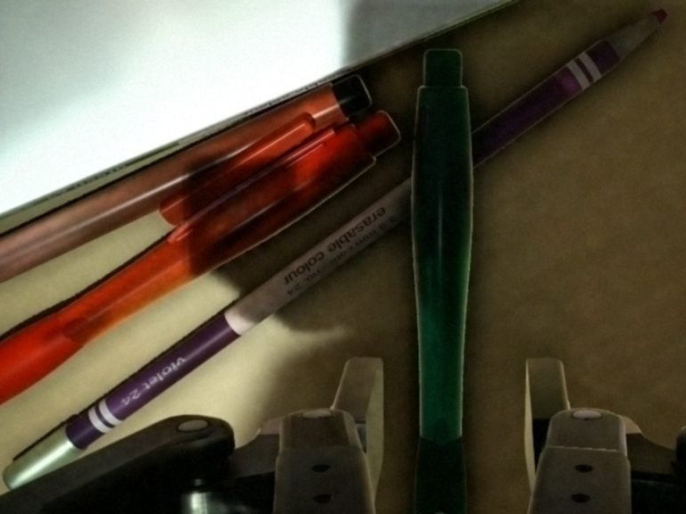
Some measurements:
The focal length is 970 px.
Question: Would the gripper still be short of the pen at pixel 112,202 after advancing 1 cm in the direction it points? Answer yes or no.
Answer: Yes.

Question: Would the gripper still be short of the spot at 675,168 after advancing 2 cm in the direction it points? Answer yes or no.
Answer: Yes.

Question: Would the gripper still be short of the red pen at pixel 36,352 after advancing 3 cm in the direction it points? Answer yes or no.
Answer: No.

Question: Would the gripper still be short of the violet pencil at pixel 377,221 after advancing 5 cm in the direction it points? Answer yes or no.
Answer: No.

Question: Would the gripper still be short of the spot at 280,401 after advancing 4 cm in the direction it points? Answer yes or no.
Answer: No.

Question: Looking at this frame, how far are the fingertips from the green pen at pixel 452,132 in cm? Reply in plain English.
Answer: Distance from the fingertips to the green pen at pixel 452,132: 5.7 cm.

